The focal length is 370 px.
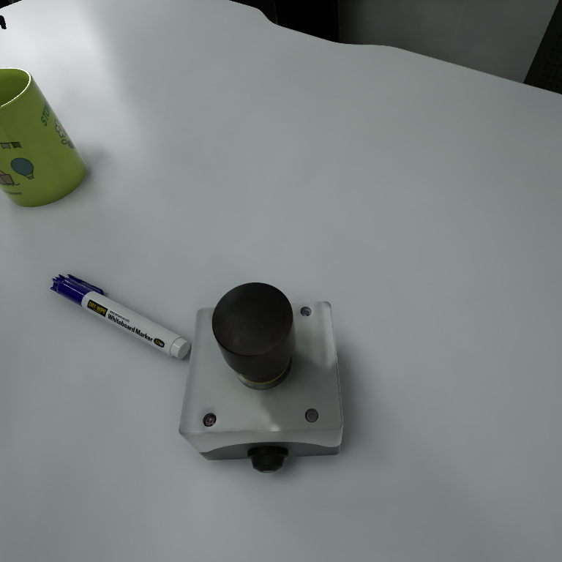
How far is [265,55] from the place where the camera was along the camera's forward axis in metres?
0.515

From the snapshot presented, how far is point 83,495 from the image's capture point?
221 mm

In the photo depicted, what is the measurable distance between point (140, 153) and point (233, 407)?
33.2 centimetres

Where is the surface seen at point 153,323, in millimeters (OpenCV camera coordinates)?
(-92, 31, 269)

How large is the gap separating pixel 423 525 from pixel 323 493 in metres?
0.053

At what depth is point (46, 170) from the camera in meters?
0.354

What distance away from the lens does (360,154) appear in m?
0.375

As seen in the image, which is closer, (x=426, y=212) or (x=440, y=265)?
(x=440, y=265)

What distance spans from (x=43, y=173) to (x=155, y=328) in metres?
0.211

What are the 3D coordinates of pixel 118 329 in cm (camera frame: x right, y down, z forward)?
(-12.3, 3.7, 28.4)

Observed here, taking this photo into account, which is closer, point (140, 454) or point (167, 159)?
point (140, 454)

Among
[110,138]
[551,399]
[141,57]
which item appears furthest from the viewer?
[141,57]

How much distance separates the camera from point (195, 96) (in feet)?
1.546

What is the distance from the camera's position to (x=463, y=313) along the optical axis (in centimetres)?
26.4

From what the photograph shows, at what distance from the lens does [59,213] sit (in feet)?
1.206

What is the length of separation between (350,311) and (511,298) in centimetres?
11.4

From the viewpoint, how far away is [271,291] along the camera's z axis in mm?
167
